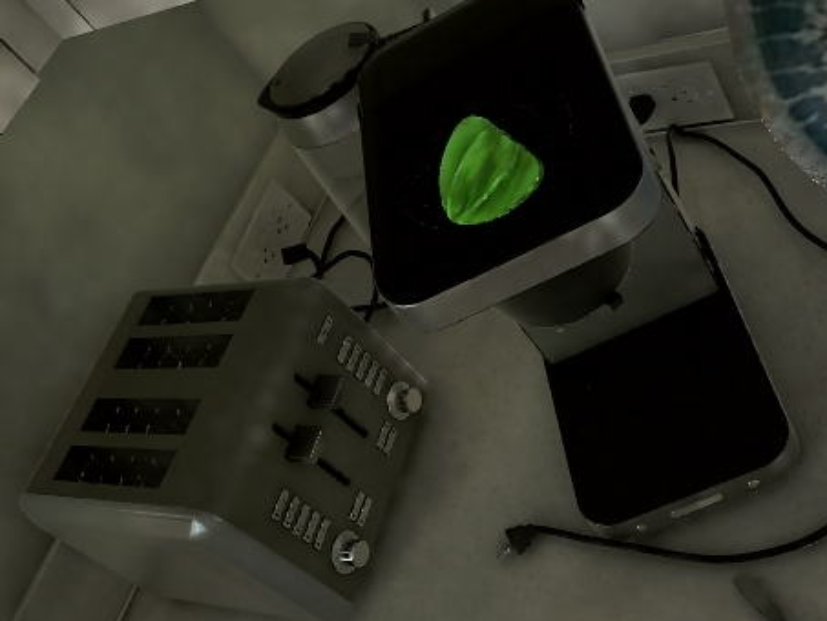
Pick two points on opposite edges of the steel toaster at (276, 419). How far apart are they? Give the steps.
Physical size ≈ 30.7 cm
Endpoints: (113, 329), (394, 485)
Size in pixels = √((394 − 113)² + (485 − 329)²) = 321 px
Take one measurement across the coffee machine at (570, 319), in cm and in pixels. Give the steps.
Physical size ≈ 41.5 cm
Endpoints: (418, 26), (676, 522)
Size in pixels = √((676 − 418)² + (522 − 26)²) = 559 px
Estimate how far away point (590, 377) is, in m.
0.879
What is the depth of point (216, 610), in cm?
98.0
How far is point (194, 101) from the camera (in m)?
1.156
